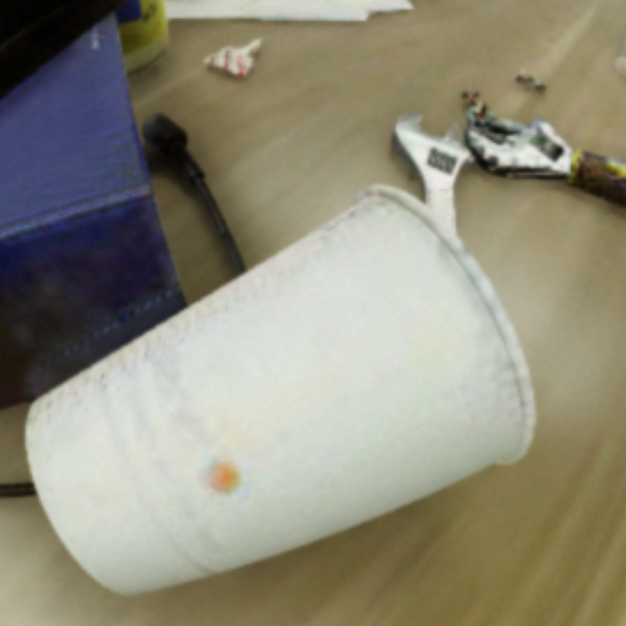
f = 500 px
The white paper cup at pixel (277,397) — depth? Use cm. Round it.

10 cm

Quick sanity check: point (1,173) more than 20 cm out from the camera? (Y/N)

N

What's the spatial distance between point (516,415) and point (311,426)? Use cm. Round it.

5 cm

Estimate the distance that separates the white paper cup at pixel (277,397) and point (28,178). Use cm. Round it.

8 cm

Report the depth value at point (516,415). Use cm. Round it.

10 cm

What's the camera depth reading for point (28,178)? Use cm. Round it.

11 cm

